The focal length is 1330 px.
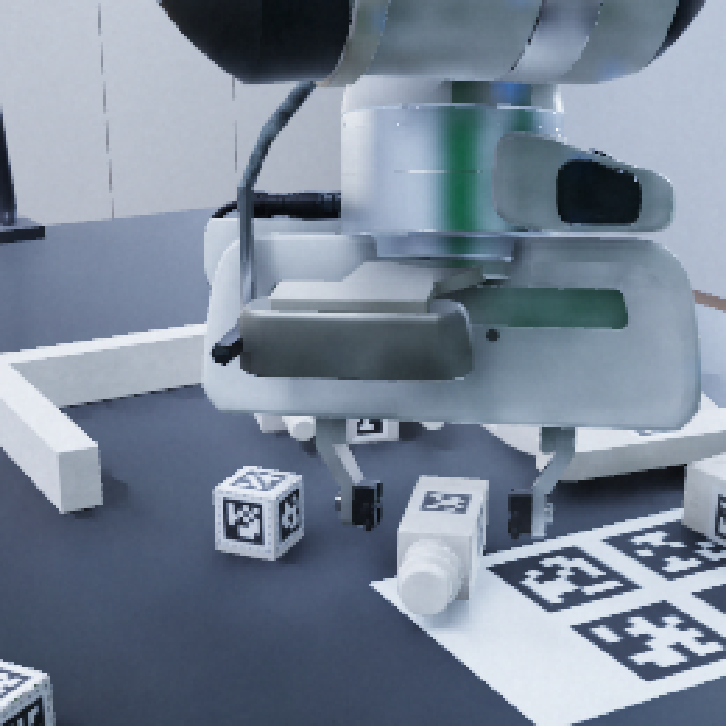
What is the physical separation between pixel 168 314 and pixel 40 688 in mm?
570

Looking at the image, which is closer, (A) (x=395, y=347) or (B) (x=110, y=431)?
(A) (x=395, y=347)

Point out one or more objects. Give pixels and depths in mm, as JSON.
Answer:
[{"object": "white marker cube", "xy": [263, 526], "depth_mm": 570}, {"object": "white block", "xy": [445, 537], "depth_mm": 531}, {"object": "white paper sheet", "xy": [551, 640], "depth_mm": 507}]

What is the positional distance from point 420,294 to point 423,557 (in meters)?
0.11

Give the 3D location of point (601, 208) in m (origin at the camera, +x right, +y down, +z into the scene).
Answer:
(0.088, -0.057, 0.497)

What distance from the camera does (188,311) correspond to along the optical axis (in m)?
0.98

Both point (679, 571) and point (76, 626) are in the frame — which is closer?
point (76, 626)

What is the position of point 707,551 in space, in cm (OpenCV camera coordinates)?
(15.1, 8.3, 58.3)

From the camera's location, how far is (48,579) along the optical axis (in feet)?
1.84

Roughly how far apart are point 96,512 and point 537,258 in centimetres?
25.3

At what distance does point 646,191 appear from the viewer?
0.49 meters

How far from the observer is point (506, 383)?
52.4 centimetres

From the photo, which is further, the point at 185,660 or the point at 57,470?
the point at 57,470

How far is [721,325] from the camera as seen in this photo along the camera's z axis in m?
0.94

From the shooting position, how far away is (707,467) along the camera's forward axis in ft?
1.96

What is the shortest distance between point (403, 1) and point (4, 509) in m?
0.34

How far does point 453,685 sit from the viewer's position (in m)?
0.48

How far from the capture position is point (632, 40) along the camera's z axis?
42.7cm
